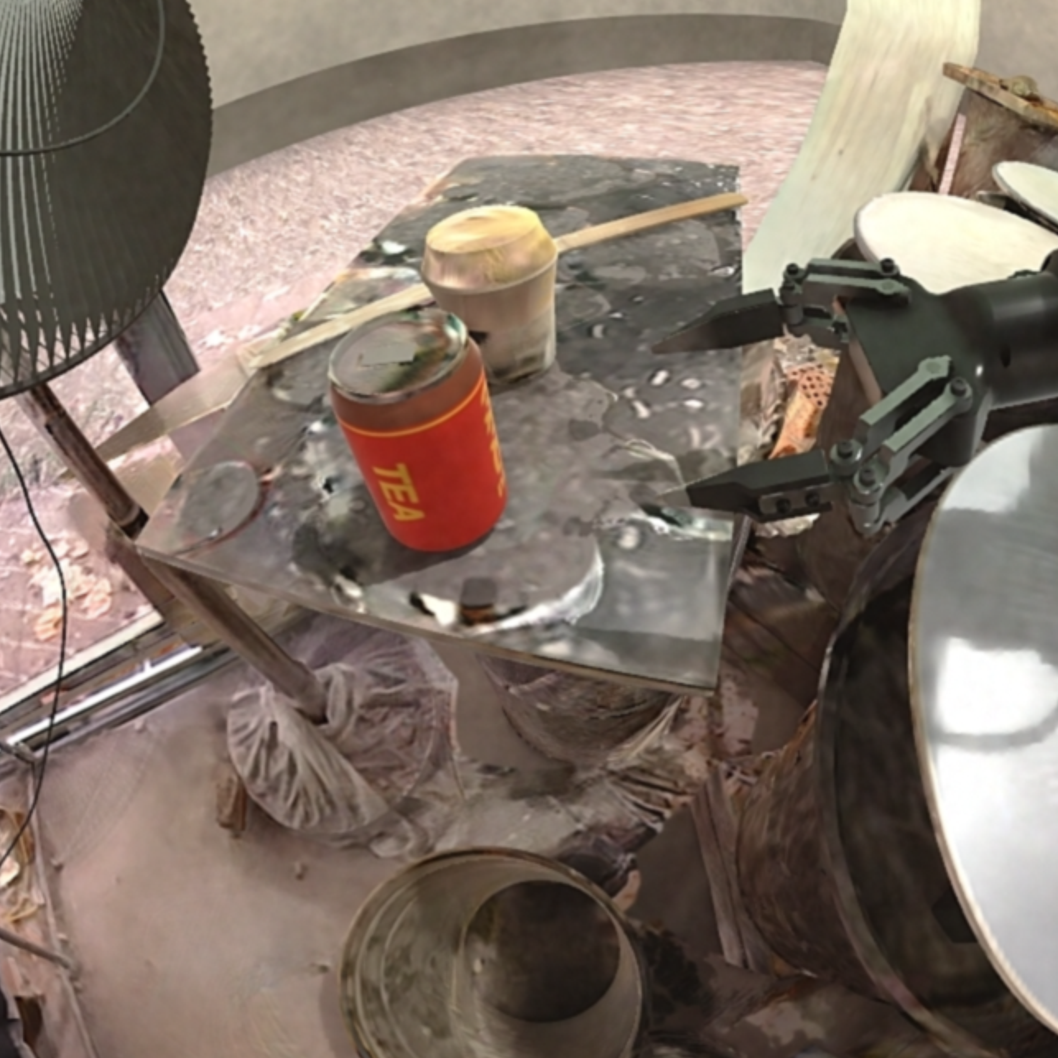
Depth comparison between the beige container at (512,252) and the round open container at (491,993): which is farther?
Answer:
the round open container
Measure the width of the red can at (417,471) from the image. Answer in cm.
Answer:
6.1 cm
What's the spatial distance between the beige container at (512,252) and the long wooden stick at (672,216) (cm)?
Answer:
27.5 cm
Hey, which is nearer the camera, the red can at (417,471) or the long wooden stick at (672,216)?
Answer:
the red can
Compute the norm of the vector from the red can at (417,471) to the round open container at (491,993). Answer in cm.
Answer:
91.9 cm
